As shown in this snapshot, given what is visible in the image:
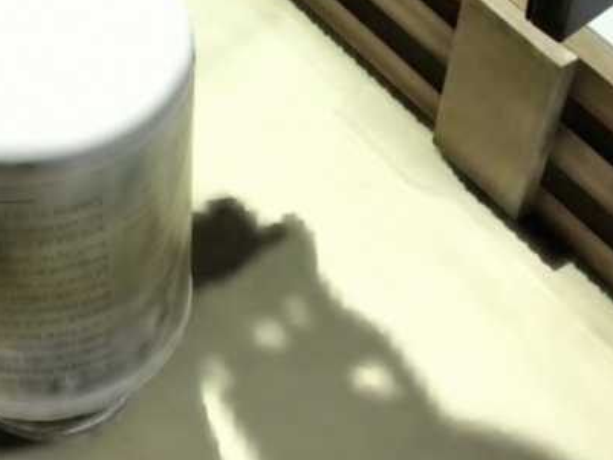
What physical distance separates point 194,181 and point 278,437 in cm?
7.1

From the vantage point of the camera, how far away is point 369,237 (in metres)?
0.313

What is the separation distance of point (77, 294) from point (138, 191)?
2.2cm

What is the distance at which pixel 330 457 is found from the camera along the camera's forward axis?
27.5 centimetres

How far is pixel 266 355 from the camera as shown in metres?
0.290

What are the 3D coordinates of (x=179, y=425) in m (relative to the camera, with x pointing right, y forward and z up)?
(-0.026, 0.277, -0.039)

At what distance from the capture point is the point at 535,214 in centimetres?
32.0

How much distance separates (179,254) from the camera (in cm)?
23.9

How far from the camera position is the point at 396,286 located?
304 mm

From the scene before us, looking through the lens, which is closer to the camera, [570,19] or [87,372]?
[570,19]

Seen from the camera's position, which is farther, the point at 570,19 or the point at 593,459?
the point at 593,459

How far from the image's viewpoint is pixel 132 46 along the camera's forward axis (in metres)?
0.210

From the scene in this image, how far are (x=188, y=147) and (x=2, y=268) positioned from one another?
0.118ft

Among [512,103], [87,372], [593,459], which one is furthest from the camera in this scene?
[512,103]

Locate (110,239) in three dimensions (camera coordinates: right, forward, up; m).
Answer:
(-0.031, 0.215, -0.001)

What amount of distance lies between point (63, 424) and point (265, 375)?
0.044m

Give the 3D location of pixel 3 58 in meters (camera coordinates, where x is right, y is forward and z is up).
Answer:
(-0.045, 0.207, 0.026)

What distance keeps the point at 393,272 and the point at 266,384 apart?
0.137 ft

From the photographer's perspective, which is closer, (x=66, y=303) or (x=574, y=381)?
(x=66, y=303)

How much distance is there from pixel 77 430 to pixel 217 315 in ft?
0.138

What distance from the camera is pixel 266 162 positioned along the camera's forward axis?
12.80 inches

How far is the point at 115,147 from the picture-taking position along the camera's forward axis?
0.201 metres

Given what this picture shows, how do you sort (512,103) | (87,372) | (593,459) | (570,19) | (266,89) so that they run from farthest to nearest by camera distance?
1. (266,89)
2. (512,103)
3. (593,459)
4. (87,372)
5. (570,19)
